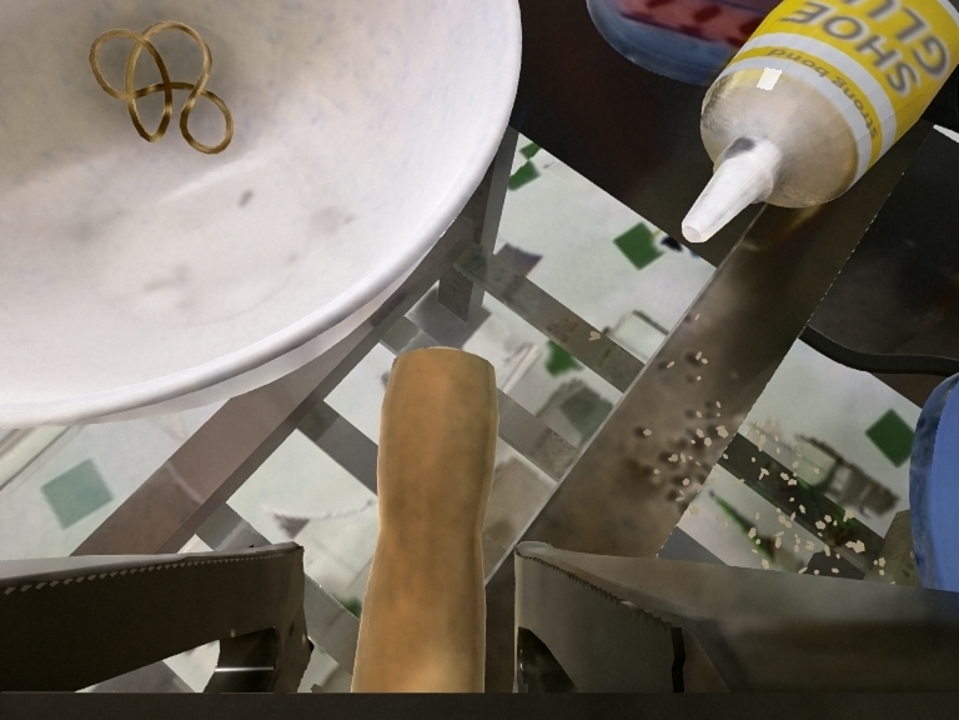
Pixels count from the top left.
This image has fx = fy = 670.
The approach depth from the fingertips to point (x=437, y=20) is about 0.033m.
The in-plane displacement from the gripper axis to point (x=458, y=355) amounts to 0.006m right and 0.029m up.
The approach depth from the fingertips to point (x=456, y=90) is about 0.026m.
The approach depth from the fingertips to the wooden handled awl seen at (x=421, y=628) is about 0.008m.
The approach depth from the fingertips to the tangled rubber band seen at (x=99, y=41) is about 0.052m.
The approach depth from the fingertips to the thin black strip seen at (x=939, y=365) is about 0.059m.
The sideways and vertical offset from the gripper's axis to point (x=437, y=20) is 0.002m right and 0.087m up.
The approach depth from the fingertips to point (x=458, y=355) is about 0.031m.
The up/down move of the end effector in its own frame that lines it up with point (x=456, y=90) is 0.074m up.
